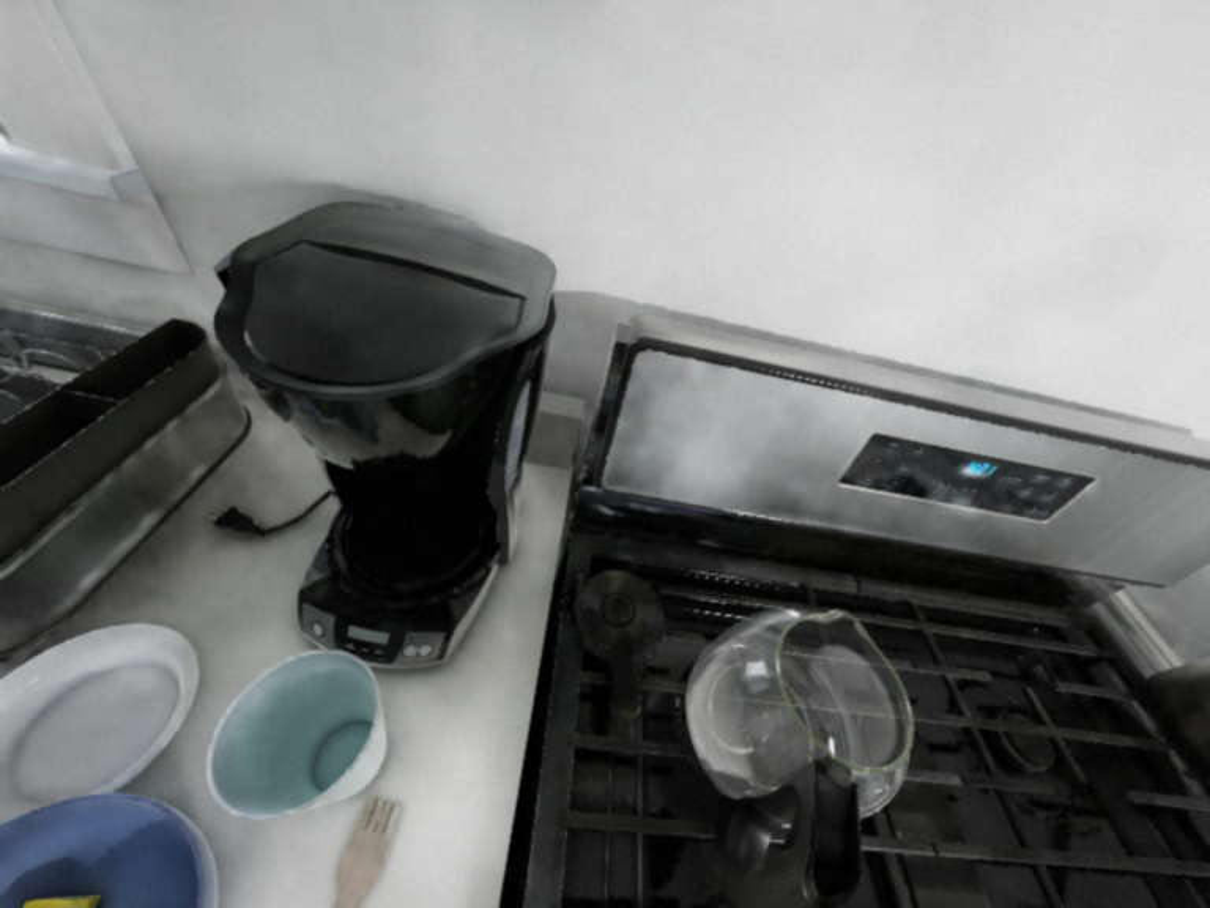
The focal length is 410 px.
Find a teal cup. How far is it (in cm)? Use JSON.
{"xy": [301, 708], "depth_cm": 30.7}
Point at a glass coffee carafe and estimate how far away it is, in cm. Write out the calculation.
Pixel: (788, 759)
Edges: (698, 758), (909, 758)
Size in the image = 909 - 698 = 211 px
Real size ≈ 15.0 cm
Depth = focal length × real size / size in the image = 410 × 15.0 / 211 = 29.1 cm
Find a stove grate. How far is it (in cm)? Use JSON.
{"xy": [564, 688], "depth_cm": 38.2}
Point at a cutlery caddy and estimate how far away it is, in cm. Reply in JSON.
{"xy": [92, 420], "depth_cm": 36.9}
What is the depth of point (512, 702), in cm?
39.4
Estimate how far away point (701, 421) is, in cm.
38.9
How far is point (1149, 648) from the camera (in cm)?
58.2
